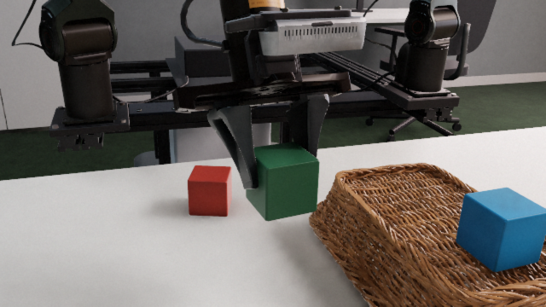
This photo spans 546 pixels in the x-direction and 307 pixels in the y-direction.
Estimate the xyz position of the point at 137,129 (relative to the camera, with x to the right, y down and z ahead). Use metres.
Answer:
(-0.238, -0.043, 0.843)

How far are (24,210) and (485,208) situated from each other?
0.541 meters

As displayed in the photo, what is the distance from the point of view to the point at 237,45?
41.0cm

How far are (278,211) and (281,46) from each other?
0.459 feet

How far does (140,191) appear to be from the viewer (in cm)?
67.2

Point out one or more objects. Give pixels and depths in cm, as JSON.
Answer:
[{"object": "blue cube", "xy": [508, 216], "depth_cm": 38.4}, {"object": "green cube", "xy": [296, 175], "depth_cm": 40.1}, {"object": "red cube", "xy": [214, 186], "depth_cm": 59.4}]

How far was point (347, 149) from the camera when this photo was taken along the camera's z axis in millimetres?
841

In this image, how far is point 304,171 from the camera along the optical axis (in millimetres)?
403

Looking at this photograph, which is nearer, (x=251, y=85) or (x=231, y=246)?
(x=251, y=85)

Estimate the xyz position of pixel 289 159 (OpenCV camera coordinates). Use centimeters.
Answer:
(1.4, 0.5, 40.6)

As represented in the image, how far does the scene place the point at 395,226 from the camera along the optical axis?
476mm

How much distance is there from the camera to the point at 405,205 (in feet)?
1.689

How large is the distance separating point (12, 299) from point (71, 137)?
0.326 meters

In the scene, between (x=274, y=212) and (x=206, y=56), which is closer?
(x=274, y=212)

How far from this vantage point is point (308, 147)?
1.400ft

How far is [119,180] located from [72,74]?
0.170 m

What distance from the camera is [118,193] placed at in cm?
66.6

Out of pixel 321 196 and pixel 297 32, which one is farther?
pixel 321 196
